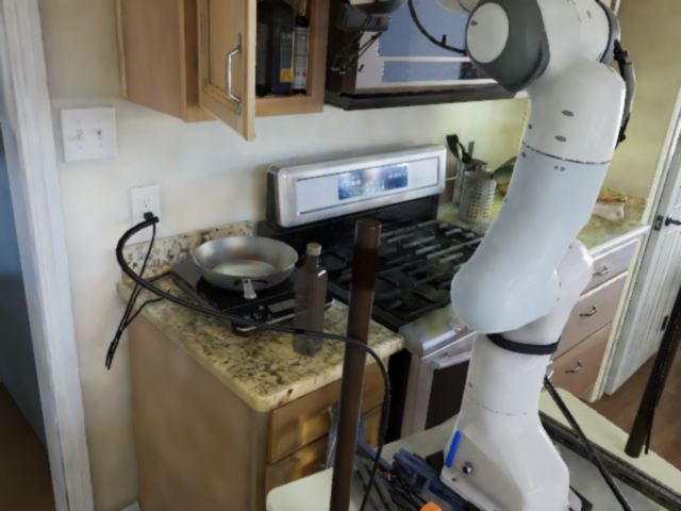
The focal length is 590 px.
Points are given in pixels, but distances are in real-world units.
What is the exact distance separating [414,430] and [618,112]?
1.024 m

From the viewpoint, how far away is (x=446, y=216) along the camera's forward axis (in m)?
2.322

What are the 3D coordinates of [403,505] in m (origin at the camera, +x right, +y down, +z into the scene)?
(0.098, 0.387, 0.916)

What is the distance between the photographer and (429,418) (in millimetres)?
1538

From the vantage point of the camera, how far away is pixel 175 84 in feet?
4.095

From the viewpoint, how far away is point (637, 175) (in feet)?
7.939

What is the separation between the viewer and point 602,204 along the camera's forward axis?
241.1 centimetres

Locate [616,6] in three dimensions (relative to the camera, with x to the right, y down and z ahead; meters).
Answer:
(1.073, -0.966, 2.299)

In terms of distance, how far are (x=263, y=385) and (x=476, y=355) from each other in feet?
1.644

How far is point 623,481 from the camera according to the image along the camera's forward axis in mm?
995

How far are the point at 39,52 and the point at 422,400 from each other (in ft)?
3.890

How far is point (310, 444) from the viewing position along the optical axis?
1.353m

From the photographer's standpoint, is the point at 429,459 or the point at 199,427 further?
the point at 199,427

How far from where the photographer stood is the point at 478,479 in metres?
0.902

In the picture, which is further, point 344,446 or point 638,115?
point 638,115

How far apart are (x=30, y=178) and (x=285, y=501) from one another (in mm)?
939

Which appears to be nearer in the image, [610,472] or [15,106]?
[610,472]
